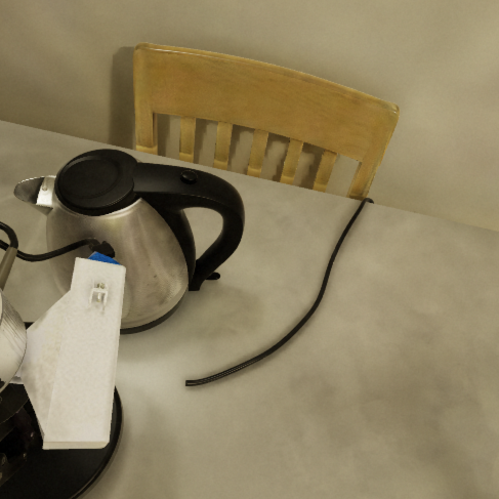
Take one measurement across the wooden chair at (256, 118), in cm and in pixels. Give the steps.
Real size ≈ 41.6 cm
Edge pixels: (134, 91), (387, 148)
Size in the image = √((387 - 134)² + (148 - 91)²) = 259 px
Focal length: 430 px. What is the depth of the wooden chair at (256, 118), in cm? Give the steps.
Depth = focal length × real size / size in the image = 430 × 41.6 / 259 = 69.1 cm
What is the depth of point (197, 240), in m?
0.630
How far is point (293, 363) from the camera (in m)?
0.546
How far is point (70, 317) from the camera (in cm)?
29.9
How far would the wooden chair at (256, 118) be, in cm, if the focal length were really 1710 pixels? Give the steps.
Depth = focal length × real size / size in the image = 1710 × 41.6 / 259 = 274.7 cm
